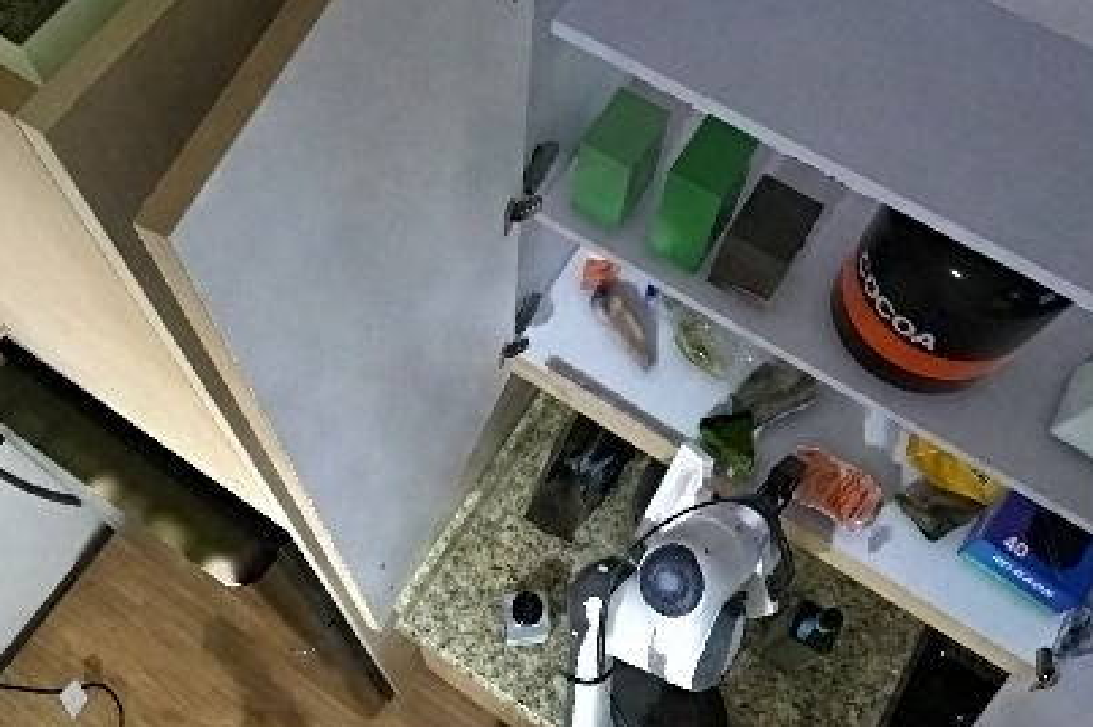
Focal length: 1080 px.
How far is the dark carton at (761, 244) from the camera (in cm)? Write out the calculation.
Physical size ≈ 13.2 cm
Opposite edges: (733, 295), (792, 190)
Size in the image = √((792 − 733)² + (295 − 190)²) = 120 px
Distance = focal length × physical size ÷ size in the image = 1080 × 13.2 ÷ 120 = 118.8 cm
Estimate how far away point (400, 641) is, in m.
2.189
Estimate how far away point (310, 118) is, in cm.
54.6
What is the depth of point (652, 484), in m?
1.829
